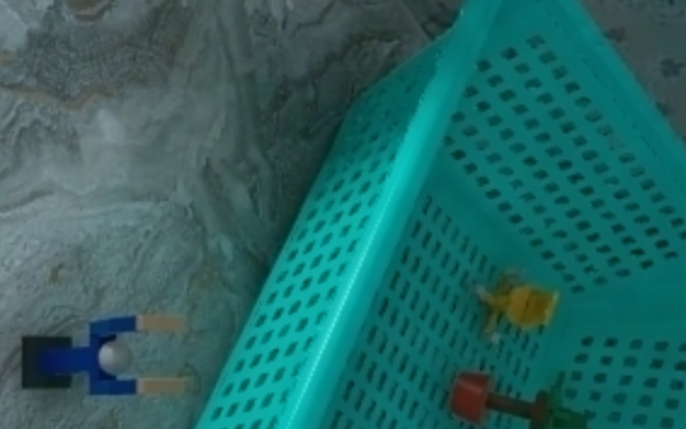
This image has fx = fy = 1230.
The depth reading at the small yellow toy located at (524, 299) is 24 inches.
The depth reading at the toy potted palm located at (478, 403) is 24 inches.
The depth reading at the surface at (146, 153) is 20 inches.
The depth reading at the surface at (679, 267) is 26 inches.
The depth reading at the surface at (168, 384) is 16 inches.
